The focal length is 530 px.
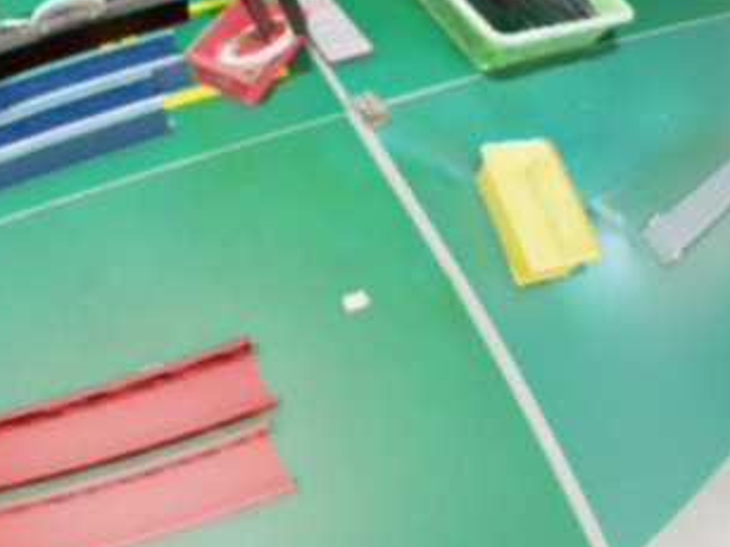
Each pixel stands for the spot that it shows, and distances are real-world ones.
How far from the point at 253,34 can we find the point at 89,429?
1.635 feet

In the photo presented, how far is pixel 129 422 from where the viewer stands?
0.423 metres

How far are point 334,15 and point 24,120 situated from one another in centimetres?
43.0

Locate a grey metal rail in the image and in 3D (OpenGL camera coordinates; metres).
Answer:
(693, 217), at (0.474, 0.060, -0.665)

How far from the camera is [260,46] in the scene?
625 millimetres

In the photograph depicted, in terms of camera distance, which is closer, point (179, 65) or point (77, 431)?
point (77, 431)

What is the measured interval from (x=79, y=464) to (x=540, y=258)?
50.1 cm

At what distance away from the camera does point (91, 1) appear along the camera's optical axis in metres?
0.506

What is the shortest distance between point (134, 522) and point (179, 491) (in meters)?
0.049

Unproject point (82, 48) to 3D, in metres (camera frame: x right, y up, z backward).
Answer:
(-0.358, 0.282, -0.564)

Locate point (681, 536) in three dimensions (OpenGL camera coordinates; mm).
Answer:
(921, -773, -1232)

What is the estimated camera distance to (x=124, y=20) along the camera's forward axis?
1.848 ft

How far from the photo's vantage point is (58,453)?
0.396m

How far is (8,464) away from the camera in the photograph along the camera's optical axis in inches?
14.89

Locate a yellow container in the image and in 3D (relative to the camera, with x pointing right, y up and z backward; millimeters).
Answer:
(548,234), at (214, 40, -596)

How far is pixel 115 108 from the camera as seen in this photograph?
1.784 feet

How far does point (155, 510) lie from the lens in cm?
40.0

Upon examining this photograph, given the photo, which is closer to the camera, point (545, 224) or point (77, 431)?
point (77, 431)
